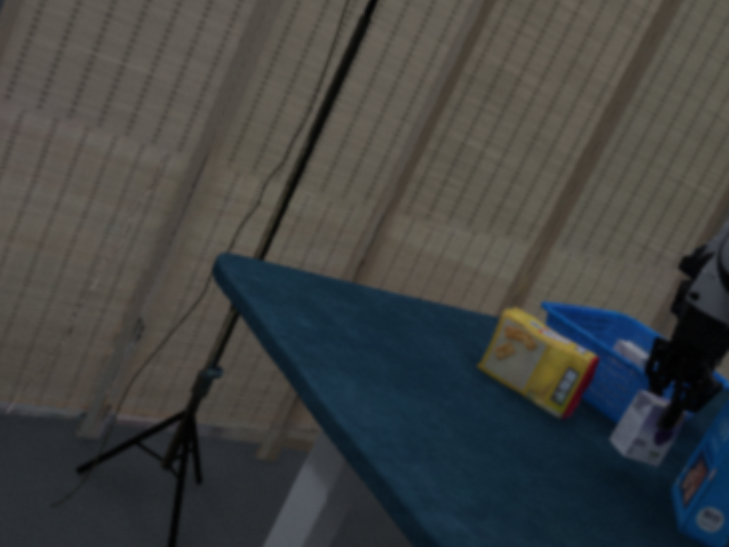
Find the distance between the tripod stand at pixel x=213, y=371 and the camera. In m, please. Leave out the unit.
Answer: 1.84
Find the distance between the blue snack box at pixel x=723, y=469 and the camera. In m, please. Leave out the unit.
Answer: 1.12
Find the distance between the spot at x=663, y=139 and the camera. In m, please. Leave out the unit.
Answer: 2.31
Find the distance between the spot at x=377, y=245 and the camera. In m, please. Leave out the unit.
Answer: 2.16
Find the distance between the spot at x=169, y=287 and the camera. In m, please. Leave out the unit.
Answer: 1.97
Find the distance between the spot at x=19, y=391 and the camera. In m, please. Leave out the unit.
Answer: 1.91
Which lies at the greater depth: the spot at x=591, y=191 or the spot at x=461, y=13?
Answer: spot at x=591, y=191
